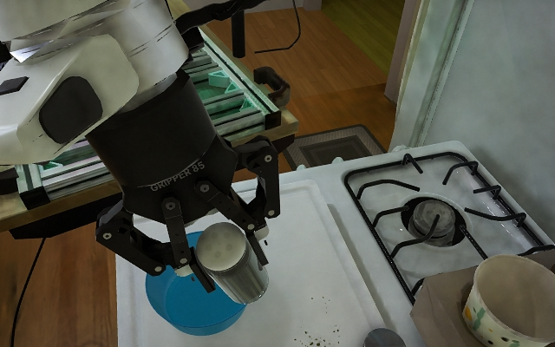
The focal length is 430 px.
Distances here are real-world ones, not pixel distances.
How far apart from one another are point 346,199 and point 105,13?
51.7 centimetres

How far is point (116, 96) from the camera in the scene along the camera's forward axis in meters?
0.214

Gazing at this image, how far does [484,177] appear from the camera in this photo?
718 mm

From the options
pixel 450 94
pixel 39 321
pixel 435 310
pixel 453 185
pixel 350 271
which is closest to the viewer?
pixel 435 310

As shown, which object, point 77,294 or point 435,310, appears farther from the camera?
point 77,294

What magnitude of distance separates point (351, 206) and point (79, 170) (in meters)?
0.478

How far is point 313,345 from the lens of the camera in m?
0.461

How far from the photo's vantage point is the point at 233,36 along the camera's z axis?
1.089 meters

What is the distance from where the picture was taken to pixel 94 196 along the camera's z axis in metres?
0.789

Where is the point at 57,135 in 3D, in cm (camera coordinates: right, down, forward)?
(-9.9, -1.7, 19.2)

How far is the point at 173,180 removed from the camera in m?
0.290

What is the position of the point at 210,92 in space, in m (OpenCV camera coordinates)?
(-0.158, -0.191, 1.007)

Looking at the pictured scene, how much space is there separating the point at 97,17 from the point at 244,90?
75.6 centimetres

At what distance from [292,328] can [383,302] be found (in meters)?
0.139

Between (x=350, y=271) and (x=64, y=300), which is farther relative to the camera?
(x=64, y=300)

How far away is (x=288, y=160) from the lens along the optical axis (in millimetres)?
2123

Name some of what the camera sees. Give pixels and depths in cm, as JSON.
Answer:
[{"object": "stove grate", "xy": [515, 216], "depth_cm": 61.9}]

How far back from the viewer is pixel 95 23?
205mm
